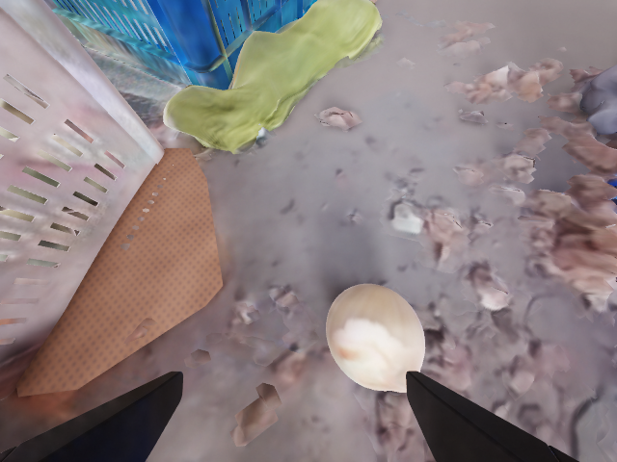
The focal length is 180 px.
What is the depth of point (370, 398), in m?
0.183
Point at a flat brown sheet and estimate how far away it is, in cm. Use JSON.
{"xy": [158, 274], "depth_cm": 22.0}
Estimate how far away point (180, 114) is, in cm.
23.6
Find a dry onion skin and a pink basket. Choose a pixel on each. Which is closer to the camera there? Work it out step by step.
Dry onion skin: at (343, 122), depth ~ 29.7 cm
Pink basket: at (50, 53), depth ~ 15.0 cm
Comparison: 15.0 < 29.7
Closer: pink basket
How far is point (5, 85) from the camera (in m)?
0.138
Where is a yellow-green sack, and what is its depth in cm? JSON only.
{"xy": [236, 112], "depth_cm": 26.9}
